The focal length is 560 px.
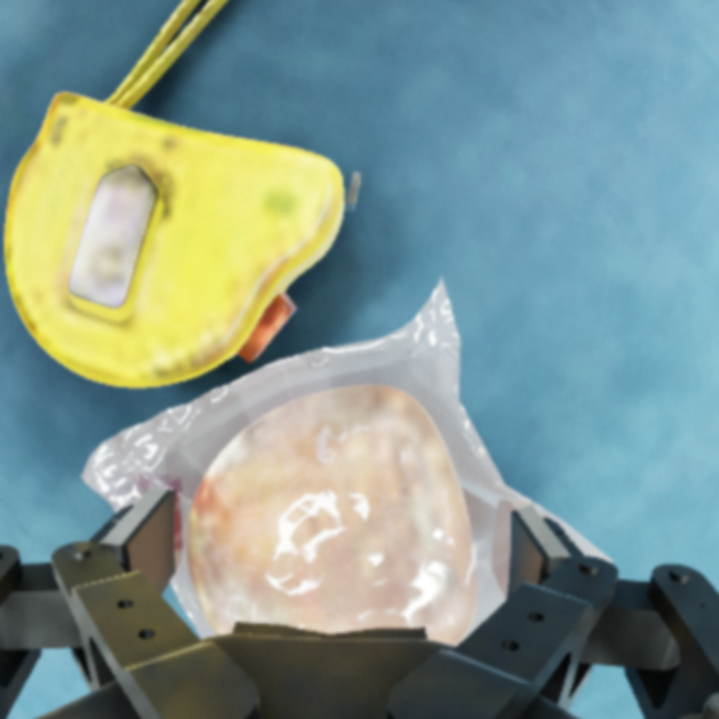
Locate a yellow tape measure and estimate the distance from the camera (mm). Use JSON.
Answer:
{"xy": [96, 205], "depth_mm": 110}

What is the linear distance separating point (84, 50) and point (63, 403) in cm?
10.9

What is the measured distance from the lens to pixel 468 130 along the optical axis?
14.5 centimetres

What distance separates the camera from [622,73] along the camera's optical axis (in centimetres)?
14.3

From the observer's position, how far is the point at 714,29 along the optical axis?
0.141 meters

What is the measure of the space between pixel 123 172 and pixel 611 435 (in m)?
0.150

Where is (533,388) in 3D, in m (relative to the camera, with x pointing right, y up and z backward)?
(0.050, -0.008, -0.154)

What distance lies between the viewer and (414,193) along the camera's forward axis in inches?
5.79

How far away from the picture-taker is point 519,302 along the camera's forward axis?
0.496 ft

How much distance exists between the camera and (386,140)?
0.145 meters

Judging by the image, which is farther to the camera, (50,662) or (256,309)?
(50,662)

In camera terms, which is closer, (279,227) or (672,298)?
(279,227)

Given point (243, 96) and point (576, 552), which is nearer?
point (576, 552)

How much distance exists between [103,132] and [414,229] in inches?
3.27

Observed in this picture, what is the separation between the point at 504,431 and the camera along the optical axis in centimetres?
15.6

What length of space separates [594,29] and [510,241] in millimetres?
75

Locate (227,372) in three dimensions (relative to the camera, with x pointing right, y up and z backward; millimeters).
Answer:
(-36, -4, -152)

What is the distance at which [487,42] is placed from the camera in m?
0.142
